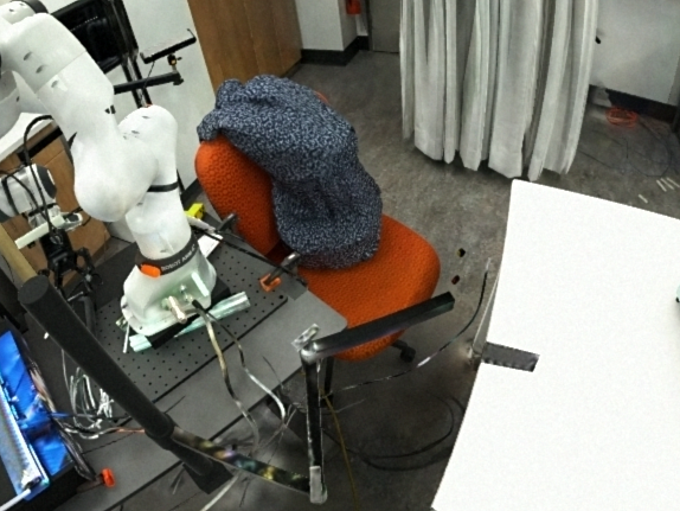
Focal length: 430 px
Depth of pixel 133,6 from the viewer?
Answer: 59.4 inches
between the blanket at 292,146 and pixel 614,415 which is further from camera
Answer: the blanket at 292,146
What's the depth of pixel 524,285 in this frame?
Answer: 33.5 inches
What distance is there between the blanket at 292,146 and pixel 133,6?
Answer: 49.0 inches
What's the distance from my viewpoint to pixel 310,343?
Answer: 20.7 inches
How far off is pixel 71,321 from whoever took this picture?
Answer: 12.3 inches
